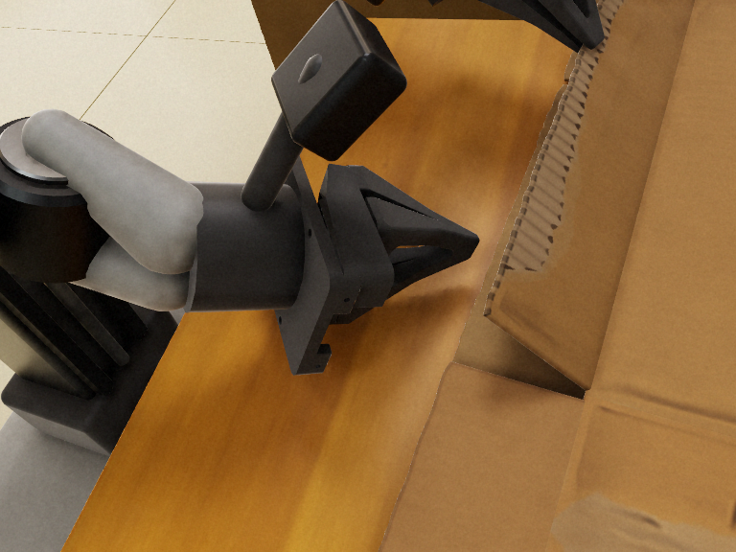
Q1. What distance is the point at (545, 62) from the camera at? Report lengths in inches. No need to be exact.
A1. That's 18 in.

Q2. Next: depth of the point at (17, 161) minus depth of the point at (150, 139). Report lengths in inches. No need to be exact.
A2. My estimate is -44 in.

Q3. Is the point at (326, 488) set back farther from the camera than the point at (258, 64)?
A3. No

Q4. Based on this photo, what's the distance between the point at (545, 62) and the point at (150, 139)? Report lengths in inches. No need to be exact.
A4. About 42 in, straight-line.

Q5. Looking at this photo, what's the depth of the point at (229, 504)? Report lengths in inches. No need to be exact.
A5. Looks like 12 in.

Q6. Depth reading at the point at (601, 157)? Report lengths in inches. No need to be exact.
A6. Depth: 14 in.

